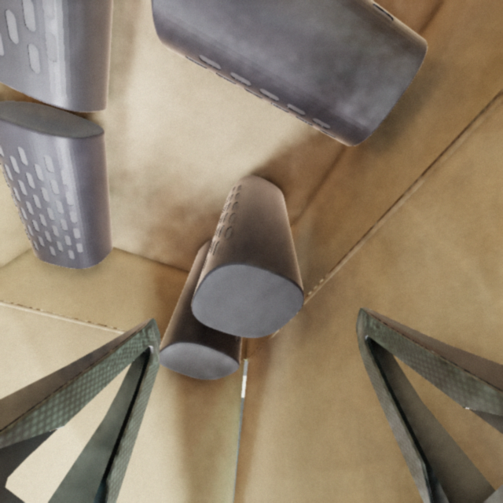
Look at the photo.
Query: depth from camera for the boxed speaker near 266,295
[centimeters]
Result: 16.6 centimeters from the camera.
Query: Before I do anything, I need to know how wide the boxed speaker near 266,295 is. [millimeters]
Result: Looks like 86 millimeters.
